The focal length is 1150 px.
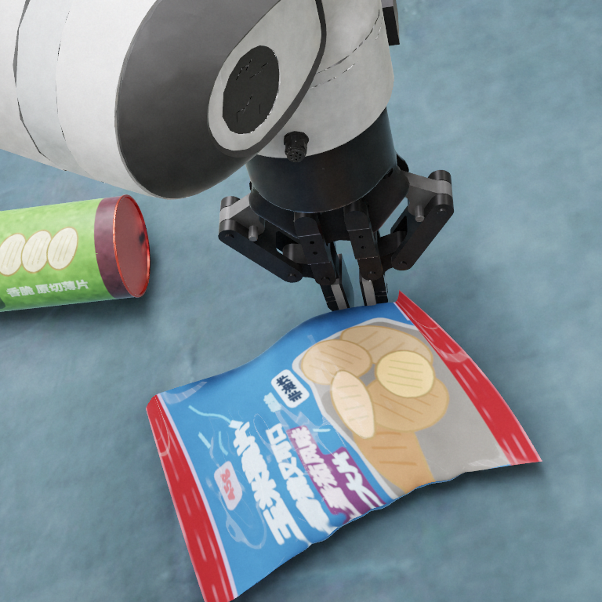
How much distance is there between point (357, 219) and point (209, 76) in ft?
0.71

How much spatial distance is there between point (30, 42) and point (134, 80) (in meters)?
0.04

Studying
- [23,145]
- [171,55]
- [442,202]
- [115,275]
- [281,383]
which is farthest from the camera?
[115,275]

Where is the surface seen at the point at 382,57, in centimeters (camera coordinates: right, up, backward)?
(3.6, 10.8, -51.2)

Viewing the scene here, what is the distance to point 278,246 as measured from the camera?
65.5cm

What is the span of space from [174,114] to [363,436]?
0.886ft

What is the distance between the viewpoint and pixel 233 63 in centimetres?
39.5

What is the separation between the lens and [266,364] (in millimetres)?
651

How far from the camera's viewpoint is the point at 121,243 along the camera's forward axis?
0.71 meters

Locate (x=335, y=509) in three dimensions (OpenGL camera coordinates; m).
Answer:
(0.018, -0.108, -0.599)

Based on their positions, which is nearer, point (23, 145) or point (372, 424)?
point (23, 145)

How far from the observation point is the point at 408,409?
618 mm

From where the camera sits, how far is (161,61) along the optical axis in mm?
381

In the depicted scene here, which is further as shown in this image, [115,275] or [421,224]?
[115,275]

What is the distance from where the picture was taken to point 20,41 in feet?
1.31

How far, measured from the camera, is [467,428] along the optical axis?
613 millimetres

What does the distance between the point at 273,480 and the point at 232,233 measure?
0.13 meters
